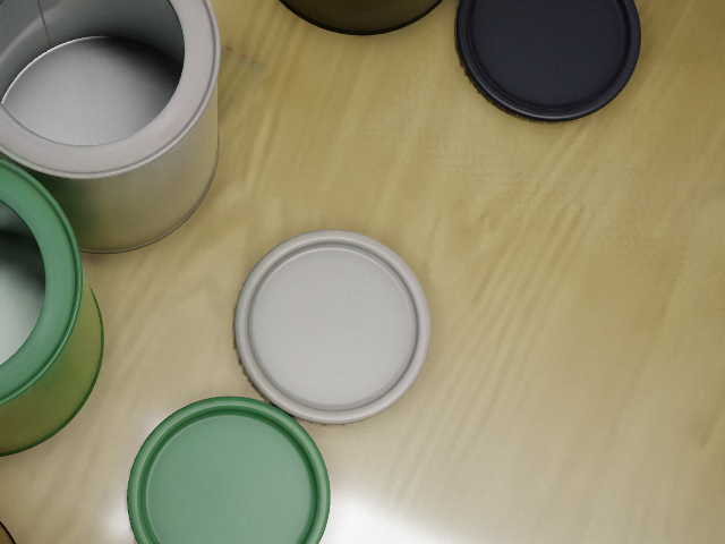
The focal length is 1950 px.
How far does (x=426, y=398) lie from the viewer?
866 mm

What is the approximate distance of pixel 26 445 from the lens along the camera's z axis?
2.767 ft

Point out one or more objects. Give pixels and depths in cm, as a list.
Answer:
- white lid (349, 312): 86.8 cm

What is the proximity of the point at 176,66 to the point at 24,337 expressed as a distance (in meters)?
0.141

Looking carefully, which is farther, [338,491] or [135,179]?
[338,491]

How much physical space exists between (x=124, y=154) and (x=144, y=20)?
135 millimetres

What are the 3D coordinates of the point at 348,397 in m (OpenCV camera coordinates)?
(-0.006, 0.055, 0.861)

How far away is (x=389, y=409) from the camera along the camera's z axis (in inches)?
34.01

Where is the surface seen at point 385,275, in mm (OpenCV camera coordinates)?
(10, 2, 873)

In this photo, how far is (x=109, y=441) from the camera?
852 millimetres

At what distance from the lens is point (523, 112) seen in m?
0.889

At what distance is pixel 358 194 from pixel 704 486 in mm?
203

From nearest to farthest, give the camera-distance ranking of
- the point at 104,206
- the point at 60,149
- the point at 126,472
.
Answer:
1. the point at 60,149
2. the point at 104,206
3. the point at 126,472

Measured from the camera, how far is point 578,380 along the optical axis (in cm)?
87.3

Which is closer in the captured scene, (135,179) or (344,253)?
(135,179)

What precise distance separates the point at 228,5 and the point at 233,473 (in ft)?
0.705

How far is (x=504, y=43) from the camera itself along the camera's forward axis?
898mm

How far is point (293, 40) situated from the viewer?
894mm
